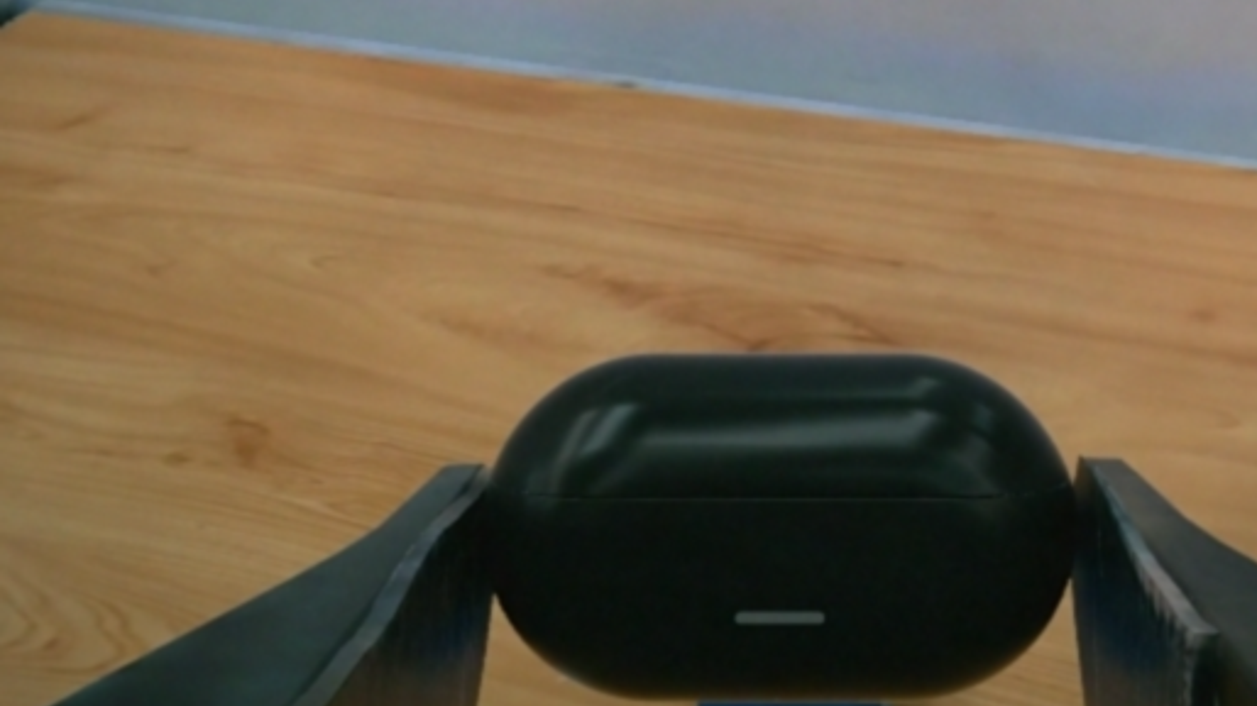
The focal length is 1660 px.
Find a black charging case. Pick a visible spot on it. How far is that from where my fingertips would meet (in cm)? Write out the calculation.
Where the fingertips would meet: pixel (780, 581), depth ≈ 20.0 cm
Black charging case: pixel (844, 533), depth ≈ 18.0 cm
Ahead = object depth - fingertip depth = 18.0 - 20.0 = -2.0 cm
Right of the fingertips ≈ 0.7 cm
Down from the fingertips ≈ -1.0 cm
Total distance = √(ahead² + right² + down²) = √((-2.0)² + 0.7² + (-1.0)²) = 2.3 cm
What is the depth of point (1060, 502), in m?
0.185
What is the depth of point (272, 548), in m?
0.462
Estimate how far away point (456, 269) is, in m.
0.578
